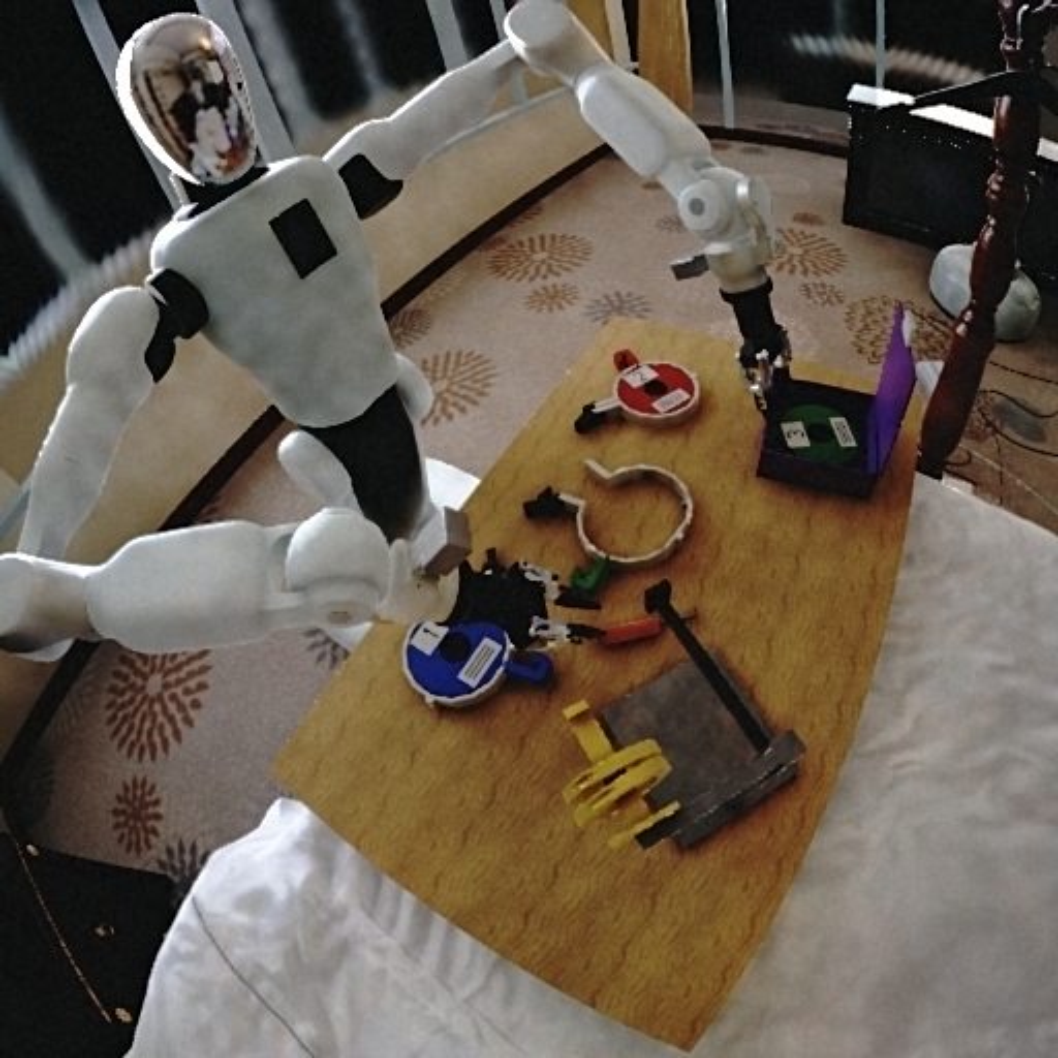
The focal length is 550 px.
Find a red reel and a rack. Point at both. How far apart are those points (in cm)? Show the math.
Red reel: pixel (680, 383), depth ≈ 84.1 cm
Rack: pixel (724, 769), depth ≈ 51.4 cm
Difference across the image ≈ 49.3 cm
Depth difference = 84.1 - 51.4 = 32.7 cm
Total distance = sqrt(difference across the image^2 + depth difference^2) = sqrt(49.3^2 + 32.7^2) = 59.2 cm
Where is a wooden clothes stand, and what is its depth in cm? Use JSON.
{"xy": [994, 253], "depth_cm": 52.0}
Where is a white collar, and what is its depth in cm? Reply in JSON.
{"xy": [430, 699], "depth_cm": 61.6}
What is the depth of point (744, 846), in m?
0.470
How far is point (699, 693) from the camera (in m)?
0.570
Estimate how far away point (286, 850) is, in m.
0.607
